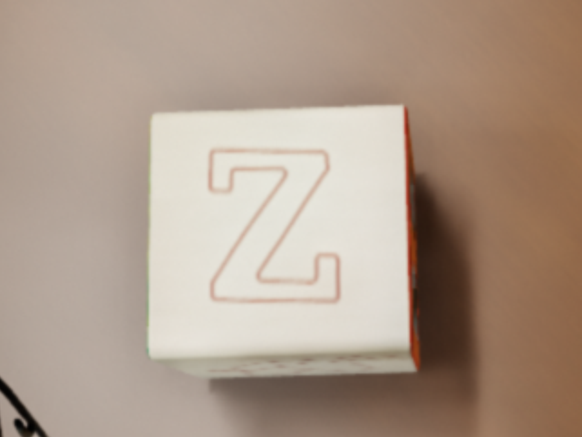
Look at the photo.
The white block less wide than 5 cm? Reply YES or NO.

YES.

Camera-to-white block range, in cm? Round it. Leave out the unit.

13

